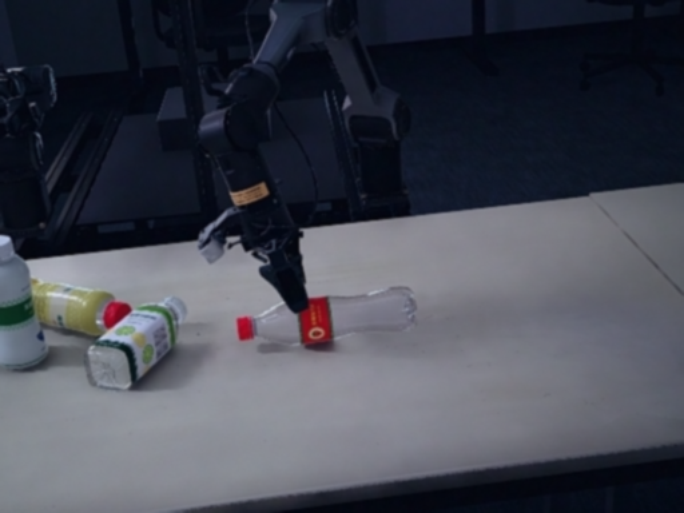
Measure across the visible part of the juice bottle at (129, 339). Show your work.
Actual size ≈ 6.8 cm
Opposite edges: (115, 325), (152, 364)
Apparent size = √((152 - 115)² + (364 - 325)²) = 54 px
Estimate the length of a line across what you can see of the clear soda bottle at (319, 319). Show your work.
Actual size ≈ 21.6 cm
Opposite edges: (250, 328), (416, 307)
Apparent size = √((416 - 250)² + (328 - 307)²) = 167 px
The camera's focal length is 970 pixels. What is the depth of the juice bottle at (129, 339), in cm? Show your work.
Distance from the camera = focal length × actual size / apparent size = 970 × 6.8 / 54 = 122.1 cm
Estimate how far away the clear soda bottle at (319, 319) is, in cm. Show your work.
Distance from the camera = focal length × actual size / apparent size = 970 × 21.6 / 167 = 125.5 cm
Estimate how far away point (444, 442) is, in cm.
105.9
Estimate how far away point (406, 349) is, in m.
1.244
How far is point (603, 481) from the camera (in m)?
1.007
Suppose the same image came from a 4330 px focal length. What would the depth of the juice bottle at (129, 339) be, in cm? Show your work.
Distance from the camera = focal length × actual size / apparent size = 4330 × 6.8 / 54 = 545.3 cm
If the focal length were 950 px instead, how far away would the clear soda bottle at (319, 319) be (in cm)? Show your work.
Distance from the camera = focal length × actual size / apparent size = 950 × 21.6 / 167 = 122.9 cm
